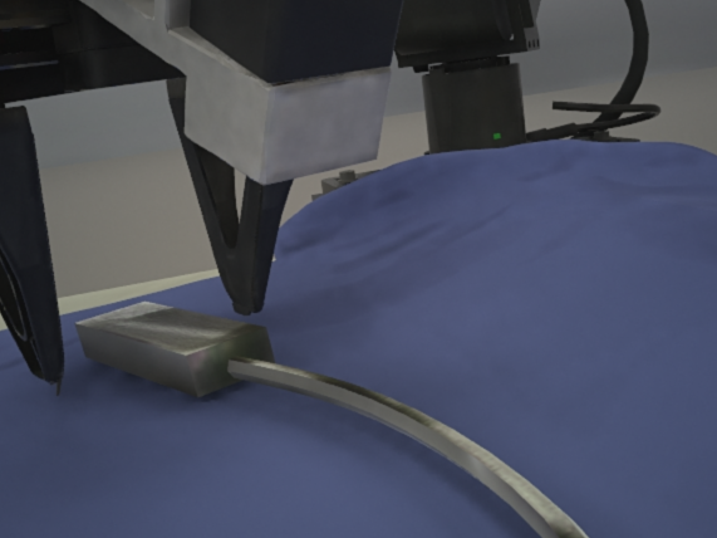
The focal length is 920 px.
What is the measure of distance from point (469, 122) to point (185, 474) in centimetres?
40.5

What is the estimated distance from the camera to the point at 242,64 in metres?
0.165

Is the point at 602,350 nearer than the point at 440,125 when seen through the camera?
Yes

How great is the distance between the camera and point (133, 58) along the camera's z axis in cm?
22.1

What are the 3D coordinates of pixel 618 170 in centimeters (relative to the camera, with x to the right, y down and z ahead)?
(11.3, -4.3, 40.2)

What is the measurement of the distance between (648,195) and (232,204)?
6.70 inches

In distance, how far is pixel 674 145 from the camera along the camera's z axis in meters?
0.419

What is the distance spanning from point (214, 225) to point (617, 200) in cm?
16.2

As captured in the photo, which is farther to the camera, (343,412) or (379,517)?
(343,412)

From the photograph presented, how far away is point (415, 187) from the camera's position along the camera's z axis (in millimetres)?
410

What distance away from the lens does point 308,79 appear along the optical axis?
0.545 feet

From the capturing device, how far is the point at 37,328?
0.232m

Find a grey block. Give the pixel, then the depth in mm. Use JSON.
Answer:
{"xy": [142, 338], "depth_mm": 256}

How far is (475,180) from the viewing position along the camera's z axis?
1.331 ft

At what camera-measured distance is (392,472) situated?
0.182 m

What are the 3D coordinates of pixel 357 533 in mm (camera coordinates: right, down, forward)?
(0, 46, 161)

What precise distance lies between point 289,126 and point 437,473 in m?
0.072

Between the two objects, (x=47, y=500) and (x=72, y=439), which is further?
(x=72, y=439)
